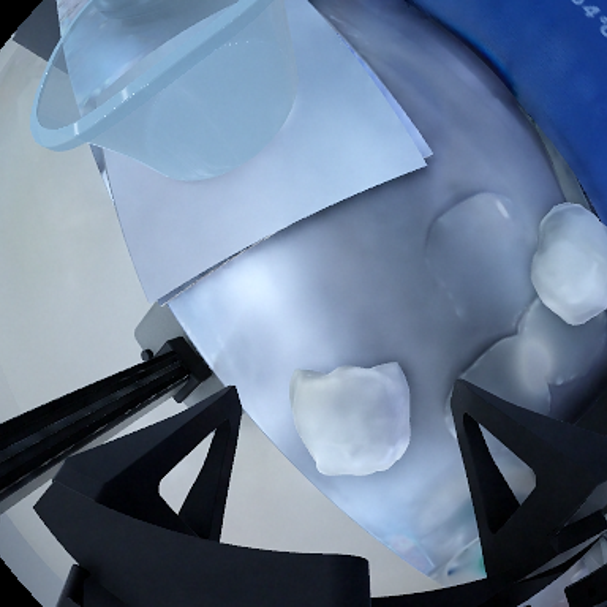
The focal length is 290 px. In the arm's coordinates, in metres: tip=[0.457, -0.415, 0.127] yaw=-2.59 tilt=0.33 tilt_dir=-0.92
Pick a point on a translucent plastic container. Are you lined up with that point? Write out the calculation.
Translucent plastic container: at (184, 113)
Going straight down, the gripper lands at: (349, 344)
Offset right in the picture ≈ -0.072 m
Offset up in the picture ≈ 0.133 m
Picture right, in the arm's axes = (cos(yaw), sin(yaw)) = (cos(-2.59), sin(-2.59)) = (-0.852, -0.524)
Picture up, in the arm's axes = (-sin(yaw), cos(yaw)) = (0.524, -0.852)
Move = offset right × picture right + offset up × picture up = -0.072 × (-0.852, -0.524) + 0.133 × (0.524, -0.852) = (0.131, -0.076) m
Target = tip + move = (0.457, -0.415) + (0.131, -0.076) = (0.588, -0.491) m
Distance to move = √(0.131² + (-0.076)²) = 0.151 m
Lined up (within 0.02 m)? 0.151 ≥ 0.02, so no
